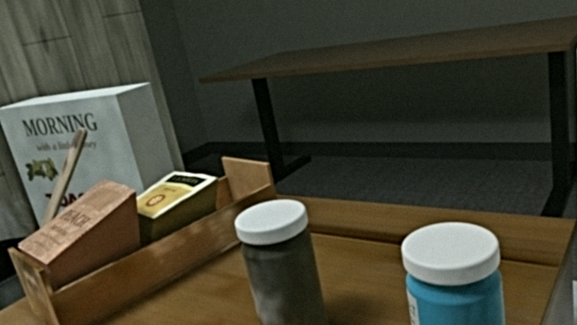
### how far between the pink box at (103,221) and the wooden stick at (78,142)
15.4 cm

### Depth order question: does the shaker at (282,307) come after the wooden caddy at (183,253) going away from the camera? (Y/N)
N

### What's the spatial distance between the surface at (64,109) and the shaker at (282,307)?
40.0 cm

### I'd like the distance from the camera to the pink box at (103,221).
37.9 cm

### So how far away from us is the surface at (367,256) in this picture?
40.1 cm

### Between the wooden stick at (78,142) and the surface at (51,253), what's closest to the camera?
the surface at (51,253)

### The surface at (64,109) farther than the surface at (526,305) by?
27.2 cm

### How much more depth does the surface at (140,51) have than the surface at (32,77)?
13.3 cm

